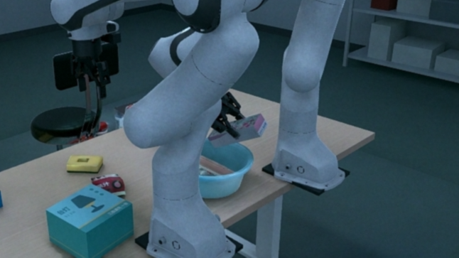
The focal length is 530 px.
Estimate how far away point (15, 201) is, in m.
1.478
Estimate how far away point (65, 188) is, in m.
1.540
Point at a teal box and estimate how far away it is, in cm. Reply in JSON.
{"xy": [70, 218], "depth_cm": 124.1}
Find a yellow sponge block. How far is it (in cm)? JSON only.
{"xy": [84, 165], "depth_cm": 161.2}
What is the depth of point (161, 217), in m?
1.235
